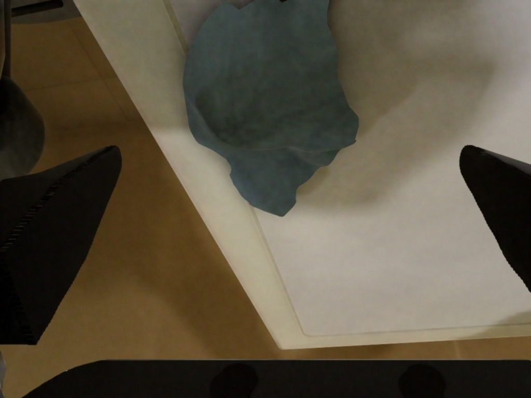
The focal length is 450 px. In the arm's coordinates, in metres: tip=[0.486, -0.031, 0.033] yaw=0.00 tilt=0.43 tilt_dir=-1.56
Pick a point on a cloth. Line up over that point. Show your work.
Cloth: at (278, 97)
Going straight down, the gripper lands at: (287, 122)
Gap right in the picture ≈ -0.003 m
Gap up in the picture ≈ 0.007 m
Picture right, in the arm's axes = (cos(yaw), sin(yaw)) = (cos(0.00), sin(0.00)) = (1.000, 0.000)
Picture up, in the arm's axes = (-sin(yaw), cos(yaw)) = (0.000, 1.000)
Move = gap right × picture right + gap up × picture up = -0.003 × (1.000, 0.000) + 0.007 × (0.000, 1.000) = (-0.003, 0.007) m
Goal = tip + move = (0.486, -0.031) + (-0.003, 0.007) = (0.483, -0.024) m
Length of the move = √((-0.003)² + 0.007²) = 0.008 m
Lined up before moving (within 0.02 m)? 0.008 < 0.02, so yes
